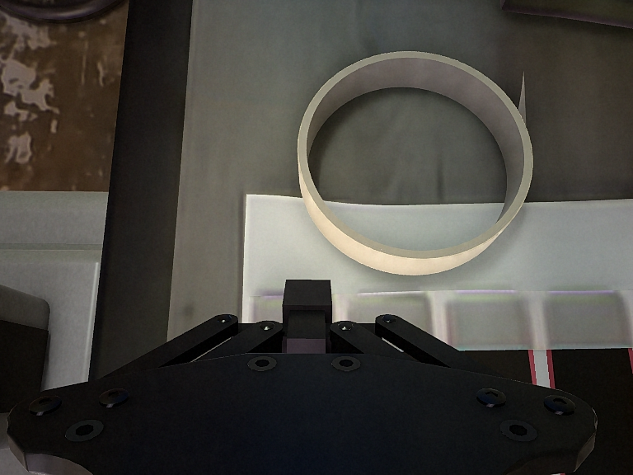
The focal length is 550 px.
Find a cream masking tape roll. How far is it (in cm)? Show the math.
Position in the image: (481, 99)
Edges: (329, 79), (492, 242)
Size in pixels = sqrt((492 - 329)**2 + (242 - 79)**2) = 231 px
Real size ~ 8.4 cm
Distance = focal length * real size / size in pixels = 550 * 8.4 / 231 = 20.0 cm
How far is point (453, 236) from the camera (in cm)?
20.5
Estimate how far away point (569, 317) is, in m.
0.195
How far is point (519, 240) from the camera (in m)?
0.205
